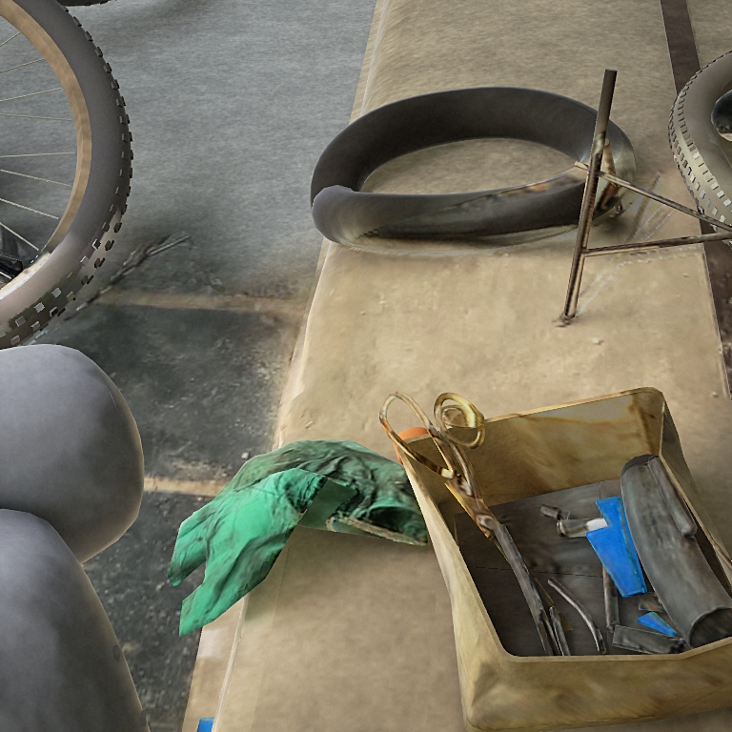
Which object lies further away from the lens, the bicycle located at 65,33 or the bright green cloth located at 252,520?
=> The bicycle
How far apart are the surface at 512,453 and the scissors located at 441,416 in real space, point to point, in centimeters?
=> Approx. 9 cm
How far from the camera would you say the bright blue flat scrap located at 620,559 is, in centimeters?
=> Approx. 120 cm
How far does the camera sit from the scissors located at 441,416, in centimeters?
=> Approx. 123 cm
